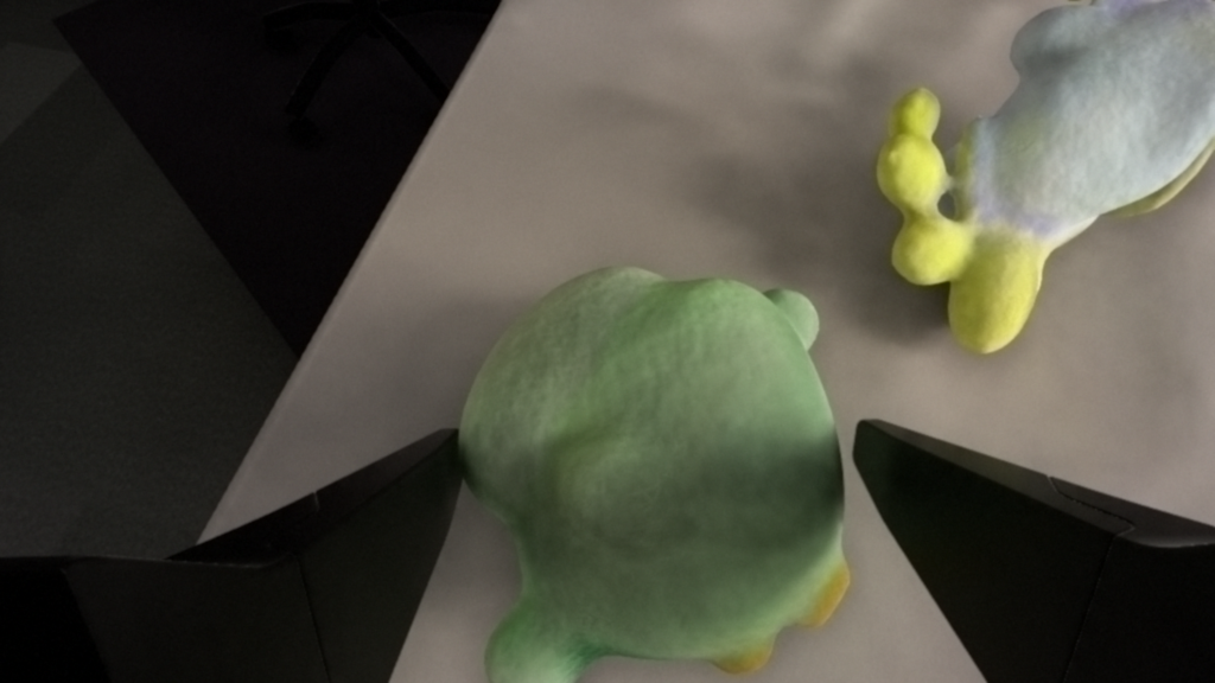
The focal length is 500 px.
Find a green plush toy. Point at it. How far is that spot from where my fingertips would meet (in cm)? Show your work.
Where the fingertips would meet: at (659, 447), depth ~ 11.2 cm
Green plush toy: at (657, 515), depth ~ 8.2 cm
Forward = object depth - fingertip depth = 8.2 - 11.2 = -3.0 cm
Right of the fingertips ~ -0.3 cm
Down from the fingertips ~ 0.5 cm
Total distance = sqrt(forward**2 + right**2 + down**2) = sqrt((-3.0)**2 + (-0.3)**2 + 0.5**2) = 3.1 cm
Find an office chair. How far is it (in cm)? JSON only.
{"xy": [374, 18], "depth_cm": 115.1}
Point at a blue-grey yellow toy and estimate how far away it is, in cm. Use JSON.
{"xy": [1024, 171], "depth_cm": 13.7}
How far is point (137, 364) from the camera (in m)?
0.955
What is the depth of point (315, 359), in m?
0.162
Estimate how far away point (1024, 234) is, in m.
0.142
